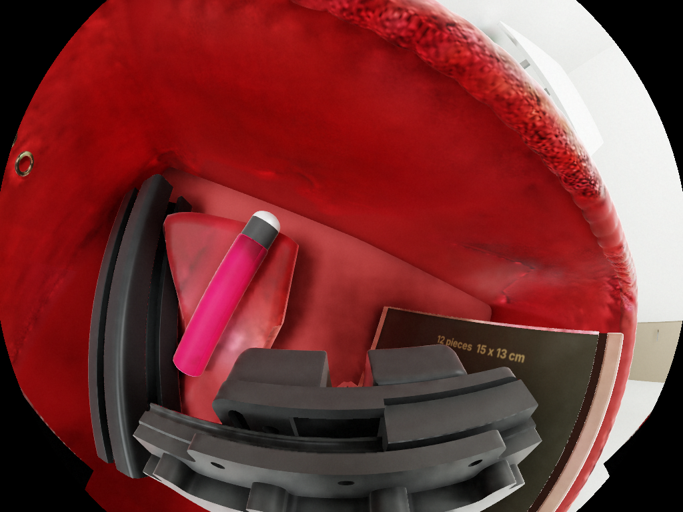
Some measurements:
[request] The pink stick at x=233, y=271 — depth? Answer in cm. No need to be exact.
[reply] 10
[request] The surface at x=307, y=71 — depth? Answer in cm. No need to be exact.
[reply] 6
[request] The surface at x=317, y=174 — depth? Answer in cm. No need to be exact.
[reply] 11
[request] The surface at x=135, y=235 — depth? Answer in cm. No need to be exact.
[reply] 9
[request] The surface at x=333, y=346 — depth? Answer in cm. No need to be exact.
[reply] 17
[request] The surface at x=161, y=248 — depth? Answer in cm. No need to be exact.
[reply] 11
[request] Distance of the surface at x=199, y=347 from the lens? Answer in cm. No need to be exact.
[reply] 9
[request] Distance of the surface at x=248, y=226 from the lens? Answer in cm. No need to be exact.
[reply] 10
